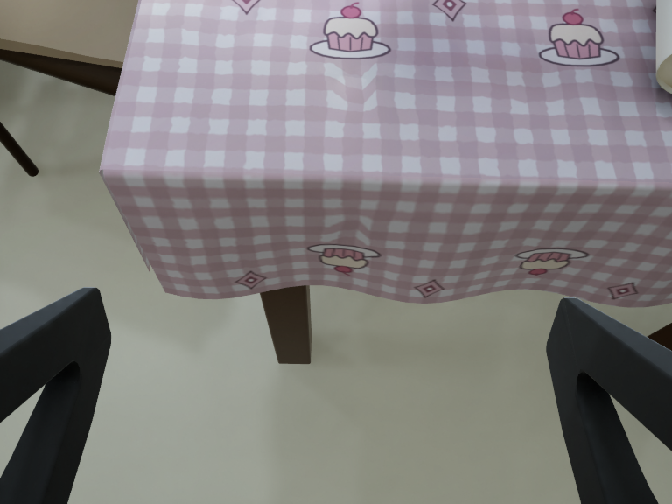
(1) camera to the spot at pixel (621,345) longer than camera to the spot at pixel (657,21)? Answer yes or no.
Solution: no
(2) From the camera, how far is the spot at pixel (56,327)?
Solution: about 9.5 centimetres
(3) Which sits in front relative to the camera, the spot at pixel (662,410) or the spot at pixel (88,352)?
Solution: the spot at pixel (662,410)
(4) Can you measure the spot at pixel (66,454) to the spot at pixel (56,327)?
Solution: about 2.4 centimetres
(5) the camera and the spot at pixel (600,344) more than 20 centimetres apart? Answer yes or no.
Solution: no
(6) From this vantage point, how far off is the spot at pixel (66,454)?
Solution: about 10.1 centimetres
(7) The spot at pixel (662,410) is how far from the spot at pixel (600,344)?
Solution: about 1.8 centimetres
